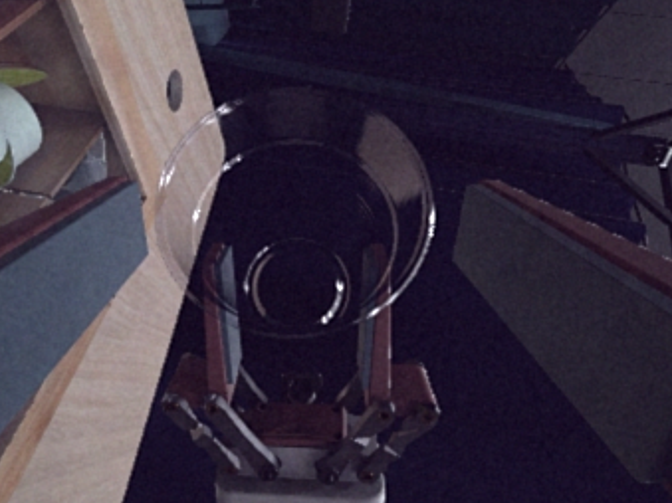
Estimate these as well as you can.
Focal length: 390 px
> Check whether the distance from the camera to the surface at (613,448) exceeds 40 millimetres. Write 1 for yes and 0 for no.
1
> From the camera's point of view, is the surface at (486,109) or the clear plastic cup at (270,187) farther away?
surface at (486,109)
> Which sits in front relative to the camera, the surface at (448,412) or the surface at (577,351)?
surface at (577,351)
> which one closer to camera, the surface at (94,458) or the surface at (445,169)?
surface at (94,458)
